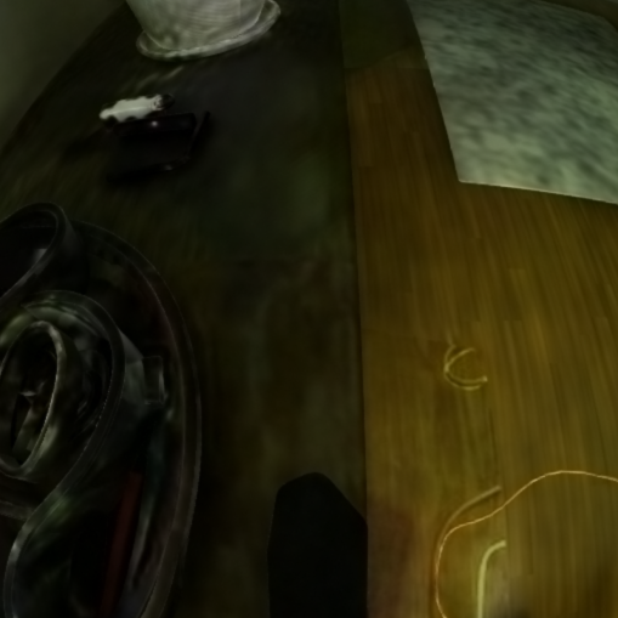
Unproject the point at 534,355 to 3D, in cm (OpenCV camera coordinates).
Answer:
(56.6, 10.1, 99.3)

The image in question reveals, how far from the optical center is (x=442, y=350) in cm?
102.0

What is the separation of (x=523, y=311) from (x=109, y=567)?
1.129 meters

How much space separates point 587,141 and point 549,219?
1.883 ft

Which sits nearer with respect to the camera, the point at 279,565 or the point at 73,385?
the point at 279,565

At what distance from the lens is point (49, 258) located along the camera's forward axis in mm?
190

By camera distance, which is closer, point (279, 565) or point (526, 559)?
point (279, 565)

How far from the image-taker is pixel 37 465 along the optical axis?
0.154 m

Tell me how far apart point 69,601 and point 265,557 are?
3.50 inches

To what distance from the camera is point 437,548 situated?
78.4 cm

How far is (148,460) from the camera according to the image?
0.558ft

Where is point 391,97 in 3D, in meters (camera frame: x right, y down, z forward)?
(0.314, -0.853, 1.596)

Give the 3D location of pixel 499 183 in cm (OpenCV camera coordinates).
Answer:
(60.8, -42.5, 129.9)

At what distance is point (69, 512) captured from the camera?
0.457 feet

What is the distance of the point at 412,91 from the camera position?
1619 millimetres

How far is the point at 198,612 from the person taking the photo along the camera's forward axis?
0.491 ft

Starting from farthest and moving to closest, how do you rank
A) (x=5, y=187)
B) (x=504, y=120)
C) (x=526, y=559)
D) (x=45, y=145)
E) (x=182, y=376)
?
(x=504, y=120) > (x=526, y=559) > (x=45, y=145) > (x=5, y=187) > (x=182, y=376)

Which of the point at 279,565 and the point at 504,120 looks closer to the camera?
the point at 279,565

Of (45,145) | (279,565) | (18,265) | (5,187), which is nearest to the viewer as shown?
(279,565)

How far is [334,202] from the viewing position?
0.852 feet

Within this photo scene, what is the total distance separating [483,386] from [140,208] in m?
0.899

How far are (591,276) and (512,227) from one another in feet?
0.918

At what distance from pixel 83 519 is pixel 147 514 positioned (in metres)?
0.029
